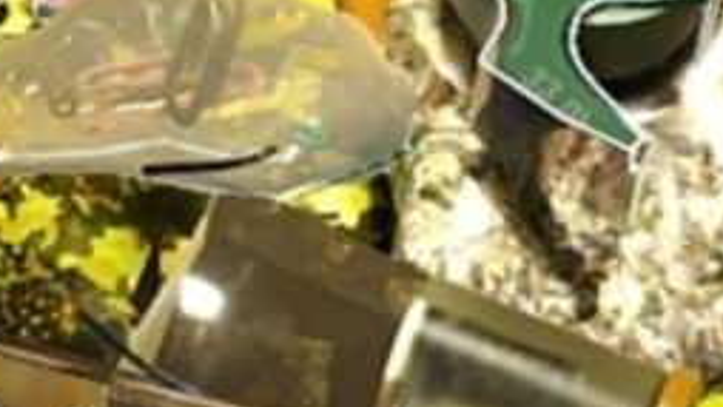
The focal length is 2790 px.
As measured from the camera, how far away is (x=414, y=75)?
599 mm

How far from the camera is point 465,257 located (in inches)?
22.63

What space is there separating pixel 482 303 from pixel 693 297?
51 mm

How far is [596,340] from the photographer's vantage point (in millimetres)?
578

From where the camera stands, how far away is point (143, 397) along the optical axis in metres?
0.552

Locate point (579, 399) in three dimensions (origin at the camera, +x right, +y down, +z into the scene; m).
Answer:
(0.043, 0.039, 0.551)

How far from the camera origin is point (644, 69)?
23.47 inches

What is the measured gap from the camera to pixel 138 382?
55.1cm

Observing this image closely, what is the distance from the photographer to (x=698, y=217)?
1.928 feet

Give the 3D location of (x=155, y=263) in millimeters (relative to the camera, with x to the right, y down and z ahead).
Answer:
(-44, 13, 601)

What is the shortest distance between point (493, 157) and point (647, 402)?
6.5cm

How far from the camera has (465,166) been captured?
0.583 meters

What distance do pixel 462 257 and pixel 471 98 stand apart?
3.8 cm

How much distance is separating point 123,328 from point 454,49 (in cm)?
9.3

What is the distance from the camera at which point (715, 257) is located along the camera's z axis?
0.586 meters

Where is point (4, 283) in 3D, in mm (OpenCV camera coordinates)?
(-77, 17, 597)
